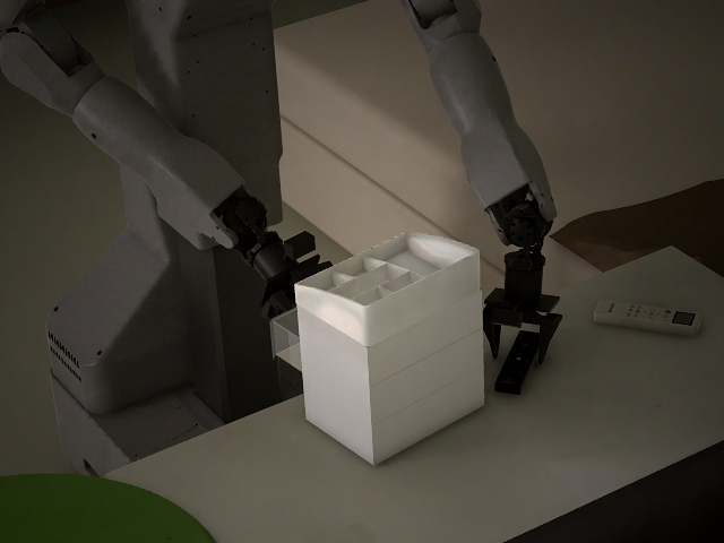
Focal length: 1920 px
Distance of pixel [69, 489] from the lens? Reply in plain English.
Maybe 2.72 m.
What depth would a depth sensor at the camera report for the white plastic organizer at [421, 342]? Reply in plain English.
About 2.70 m.
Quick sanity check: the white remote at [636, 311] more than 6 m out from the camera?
no
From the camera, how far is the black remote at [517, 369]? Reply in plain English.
About 2.90 m.
